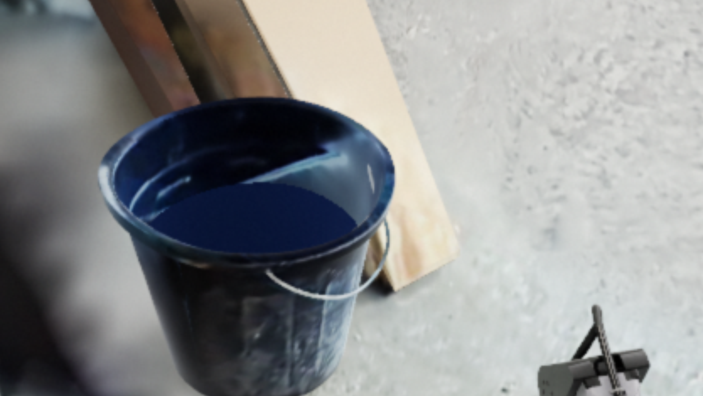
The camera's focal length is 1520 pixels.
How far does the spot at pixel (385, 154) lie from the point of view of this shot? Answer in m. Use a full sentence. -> The spot at pixel (385, 154) sits 2.15 meters from the camera.
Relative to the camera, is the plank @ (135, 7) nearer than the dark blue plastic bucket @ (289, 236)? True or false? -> false
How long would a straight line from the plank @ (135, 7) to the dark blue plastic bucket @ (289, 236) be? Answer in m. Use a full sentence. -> The real-world distance between the plank @ (135, 7) and the dark blue plastic bucket @ (289, 236) is approximately 0.81 meters.
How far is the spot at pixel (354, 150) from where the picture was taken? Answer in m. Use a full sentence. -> The distance between the camera and the spot at pixel (354, 150) comes out to 2.21 meters.
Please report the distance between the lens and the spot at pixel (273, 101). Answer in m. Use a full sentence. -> The estimated depth of the spot at pixel (273, 101) from the camera is 2.26 meters.
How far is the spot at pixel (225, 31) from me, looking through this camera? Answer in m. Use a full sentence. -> The range from the camera to the spot at pixel (225, 31) is 2.98 meters.
